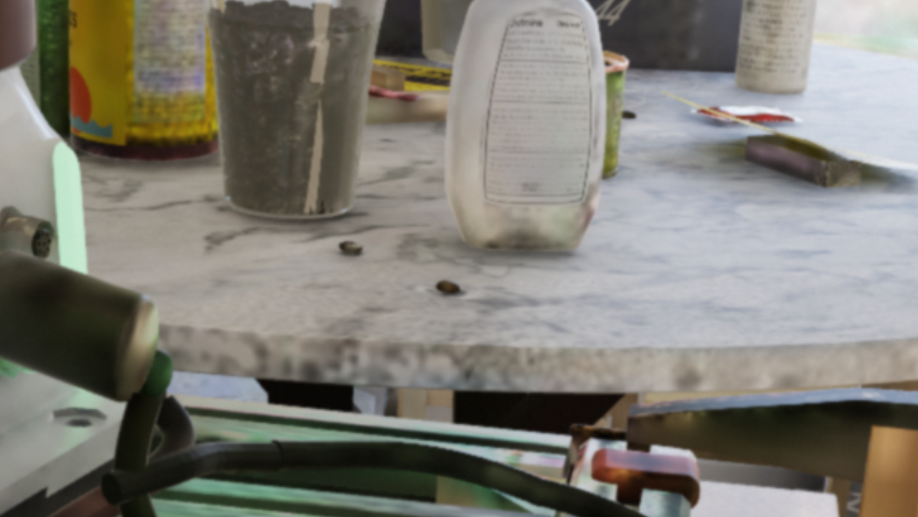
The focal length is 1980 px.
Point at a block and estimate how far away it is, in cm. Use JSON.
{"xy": [788, 155], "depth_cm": 111.0}
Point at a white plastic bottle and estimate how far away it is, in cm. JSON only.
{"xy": [529, 75], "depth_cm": 87.8}
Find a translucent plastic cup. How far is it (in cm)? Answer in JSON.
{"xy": [265, 96], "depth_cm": 91.5}
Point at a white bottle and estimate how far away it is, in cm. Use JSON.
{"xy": [771, 48], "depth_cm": 136.8}
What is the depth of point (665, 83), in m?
1.403
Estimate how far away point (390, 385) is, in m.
0.767
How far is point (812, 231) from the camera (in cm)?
98.7
